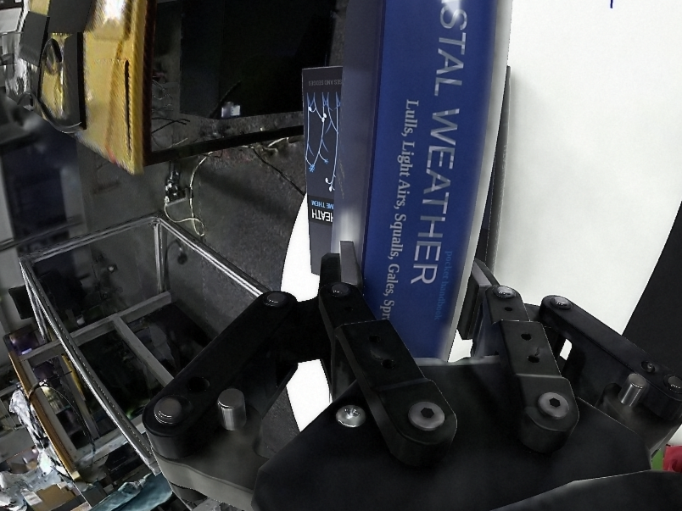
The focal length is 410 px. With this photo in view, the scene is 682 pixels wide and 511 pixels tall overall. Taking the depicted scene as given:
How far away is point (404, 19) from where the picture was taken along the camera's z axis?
0.10 meters

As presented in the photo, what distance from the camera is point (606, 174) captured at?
11.53 inches

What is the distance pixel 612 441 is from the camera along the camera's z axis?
0.217ft

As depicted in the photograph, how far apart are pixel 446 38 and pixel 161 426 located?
0.391 feet

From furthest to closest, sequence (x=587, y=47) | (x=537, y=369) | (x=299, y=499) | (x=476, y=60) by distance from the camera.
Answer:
(x=587, y=47), (x=476, y=60), (x=537, y=369), (x=299, y=499)

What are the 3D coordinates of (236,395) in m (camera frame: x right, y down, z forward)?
(-0.021, 0.029, 0.078)

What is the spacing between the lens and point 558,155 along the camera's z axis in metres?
0.32

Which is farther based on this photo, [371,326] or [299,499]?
[371,326]

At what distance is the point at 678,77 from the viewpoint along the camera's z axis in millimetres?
225

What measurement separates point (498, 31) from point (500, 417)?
0.354 ft

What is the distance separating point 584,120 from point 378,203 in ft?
0.91

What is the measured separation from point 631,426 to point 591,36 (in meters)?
0.32

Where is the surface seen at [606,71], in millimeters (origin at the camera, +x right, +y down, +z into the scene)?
(221, -149, 263)

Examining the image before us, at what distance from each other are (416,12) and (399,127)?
1.36 inches

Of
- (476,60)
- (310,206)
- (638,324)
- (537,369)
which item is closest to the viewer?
(537,369)

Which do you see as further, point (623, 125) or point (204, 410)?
point (623, 125)

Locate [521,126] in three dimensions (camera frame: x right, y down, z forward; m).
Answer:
(0.162, -0.114, 0.327)

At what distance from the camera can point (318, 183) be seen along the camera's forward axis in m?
0.43

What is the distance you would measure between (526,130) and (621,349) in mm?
284

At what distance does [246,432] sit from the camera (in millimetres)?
78

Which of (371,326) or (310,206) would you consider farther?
(310,206)

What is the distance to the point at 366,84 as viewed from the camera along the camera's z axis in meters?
0.13

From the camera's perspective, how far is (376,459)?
0.07 m
